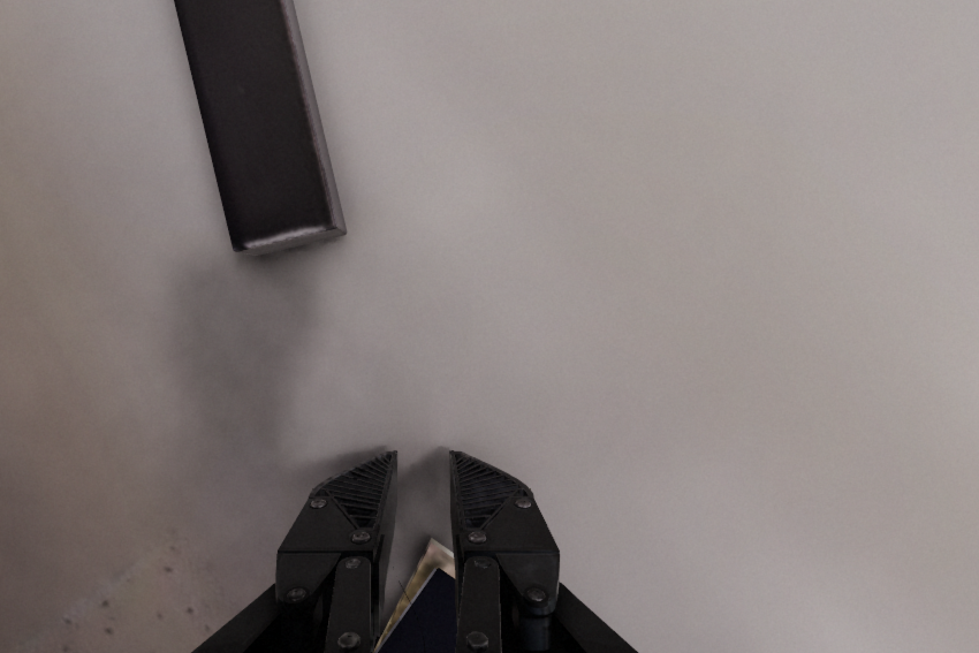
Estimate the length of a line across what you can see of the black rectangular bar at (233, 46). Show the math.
Real size: about 4.4 cm
Edges: (187, 58), (300, 31)
Size in the image = sqrt((300 - 187)^2 + (58 - 31)^2) = 116 px
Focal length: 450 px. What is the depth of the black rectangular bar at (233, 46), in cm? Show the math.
Distance = focal length * real size / size in the image = 450 * 4.4 / 116 = 17.1 cm
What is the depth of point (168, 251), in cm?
19.6
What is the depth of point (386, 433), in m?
0.197
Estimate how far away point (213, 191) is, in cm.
19.5
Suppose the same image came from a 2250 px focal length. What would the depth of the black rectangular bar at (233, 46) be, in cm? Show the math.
Distance = focal length * real size / size in the image = 2250 * 4.4 / 116 = 85.3 cm
